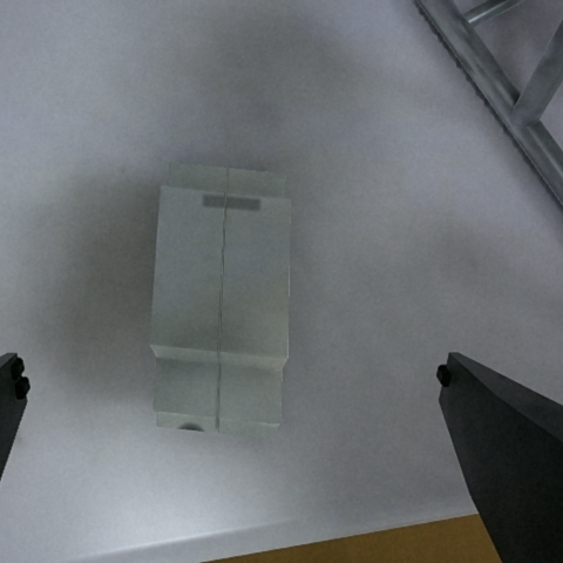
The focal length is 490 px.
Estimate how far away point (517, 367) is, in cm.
16.4
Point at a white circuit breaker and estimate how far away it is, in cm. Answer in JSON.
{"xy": [197, 304], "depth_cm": 11.5}
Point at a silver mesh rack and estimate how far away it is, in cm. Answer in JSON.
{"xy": [557, 58], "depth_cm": 14.1}
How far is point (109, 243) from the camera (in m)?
0.17
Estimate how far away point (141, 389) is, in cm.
16.1
